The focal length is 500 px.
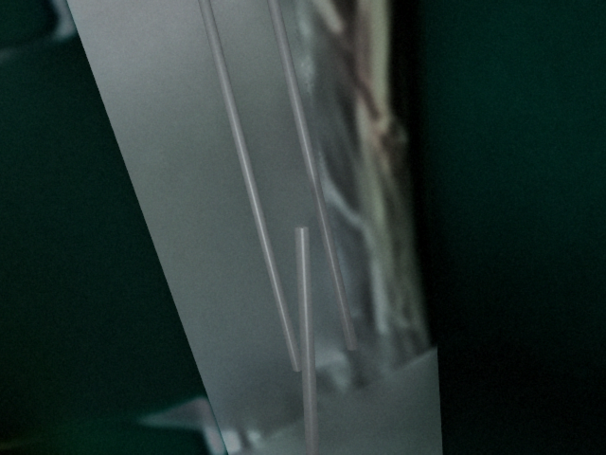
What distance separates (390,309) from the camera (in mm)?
214

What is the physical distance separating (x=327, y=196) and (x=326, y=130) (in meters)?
0.03

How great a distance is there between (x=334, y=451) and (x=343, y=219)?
108 millimetres

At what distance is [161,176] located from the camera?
0.22m

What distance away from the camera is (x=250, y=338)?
225 mm

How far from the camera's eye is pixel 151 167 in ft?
0.71

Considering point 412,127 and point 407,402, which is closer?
point 412,127

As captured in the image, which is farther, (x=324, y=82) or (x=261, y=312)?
(x=261, y=312)

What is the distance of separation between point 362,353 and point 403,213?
6.4 centimetres

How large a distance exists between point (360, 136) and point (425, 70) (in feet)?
0.11

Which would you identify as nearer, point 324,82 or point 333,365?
point 324,82

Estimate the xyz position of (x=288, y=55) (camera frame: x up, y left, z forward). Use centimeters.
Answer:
(6.7, 0.6, 19.5)

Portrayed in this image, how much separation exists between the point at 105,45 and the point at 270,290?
0.13m

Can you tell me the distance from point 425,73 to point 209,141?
0.09m

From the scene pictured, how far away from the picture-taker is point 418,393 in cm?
22.0

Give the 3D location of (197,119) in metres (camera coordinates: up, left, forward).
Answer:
(0.045, 0.045, 0.209)

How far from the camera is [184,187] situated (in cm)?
21.5

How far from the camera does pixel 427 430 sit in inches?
8.76

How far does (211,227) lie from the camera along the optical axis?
21.7 cm

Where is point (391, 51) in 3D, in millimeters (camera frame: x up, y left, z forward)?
(68, -34, 195)

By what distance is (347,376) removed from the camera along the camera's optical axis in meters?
0.22
